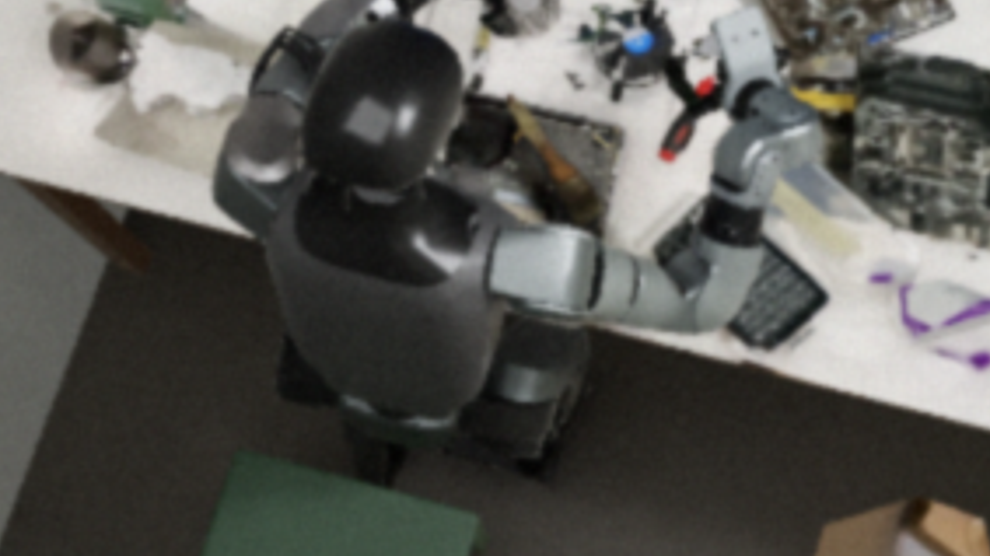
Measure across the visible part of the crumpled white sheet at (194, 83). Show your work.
Physical span ~ 11.1 cm
Endpoints: (136, 67), (230, 94)
Apparent span = sqrt((230 - 136)**2 + (94 - 67)**2) = 98 px
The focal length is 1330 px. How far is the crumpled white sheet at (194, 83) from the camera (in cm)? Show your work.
Distance from the camera = focal length * physical span / apparent span = 1330 * 11.1 / 98 = 150.6 cm
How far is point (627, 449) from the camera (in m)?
2.13
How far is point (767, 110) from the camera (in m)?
1.24
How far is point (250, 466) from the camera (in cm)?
167.9
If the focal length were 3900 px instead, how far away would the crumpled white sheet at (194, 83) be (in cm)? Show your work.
Distance from the camera = focal length * physical span / apparent span = 3900 * 11.1 / 98 = 441.7 cm
